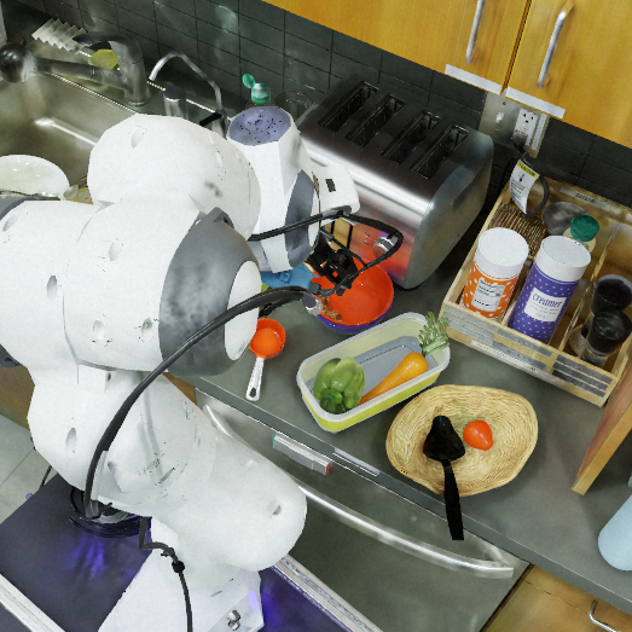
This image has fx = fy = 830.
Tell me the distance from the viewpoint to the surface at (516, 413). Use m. About 1.24 m.
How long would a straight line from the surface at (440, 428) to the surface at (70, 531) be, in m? About 0.56 m.
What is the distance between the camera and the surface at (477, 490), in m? About 1.16 m.
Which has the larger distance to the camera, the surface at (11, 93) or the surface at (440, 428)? The surface at (11, 93).
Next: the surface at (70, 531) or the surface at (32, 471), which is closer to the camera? The surface at (70, 531).
